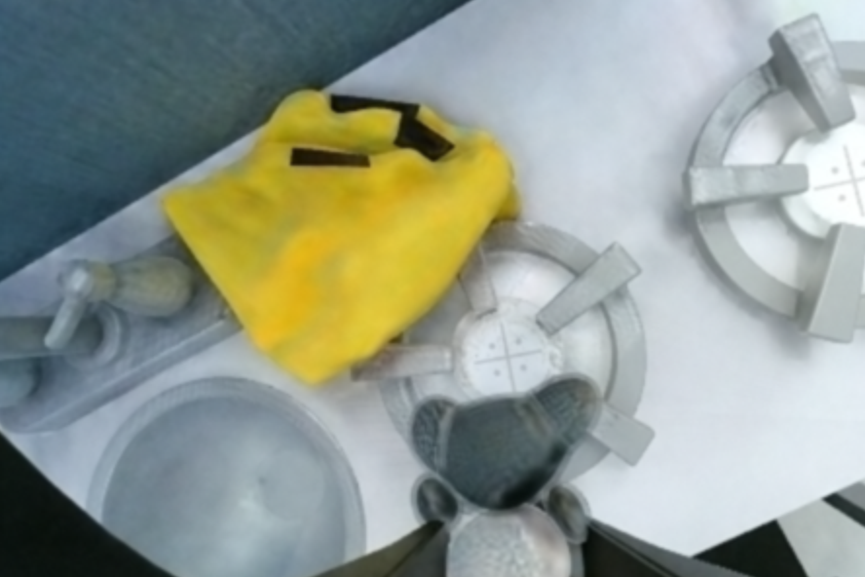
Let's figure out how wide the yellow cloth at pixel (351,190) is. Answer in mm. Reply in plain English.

In reality, the yellow cloth at pixel (351,190) is 136 millimetres wide.

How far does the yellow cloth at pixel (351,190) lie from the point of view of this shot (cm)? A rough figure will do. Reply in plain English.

The distance between the lens and the yellow cloth at pixel (351,190) is 17 centimetres.

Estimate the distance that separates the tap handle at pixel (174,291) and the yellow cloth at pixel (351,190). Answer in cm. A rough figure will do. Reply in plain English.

The real-world distance between the tap handle at pixel (174,291) and the yellow cloth at pixel (351,190) is approximately 10 centimetres.

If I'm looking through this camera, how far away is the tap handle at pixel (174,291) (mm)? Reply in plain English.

Looking through the camera, the tap handle at pixel (174,291) is about 185 millimetres away.

